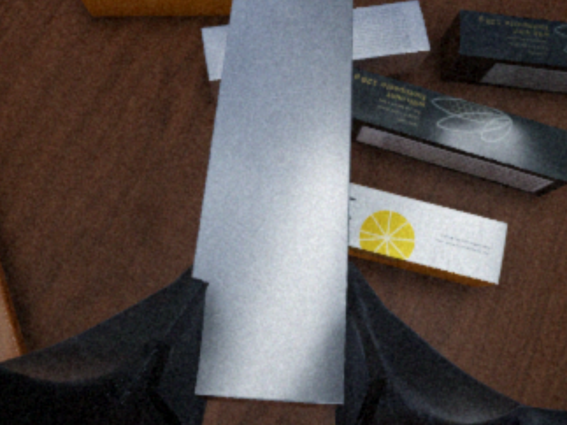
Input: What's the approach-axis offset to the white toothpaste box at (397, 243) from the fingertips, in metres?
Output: 0.120 m.
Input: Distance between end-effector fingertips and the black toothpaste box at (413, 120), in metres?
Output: 0.241 m.
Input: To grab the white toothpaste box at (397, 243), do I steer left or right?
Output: Right.
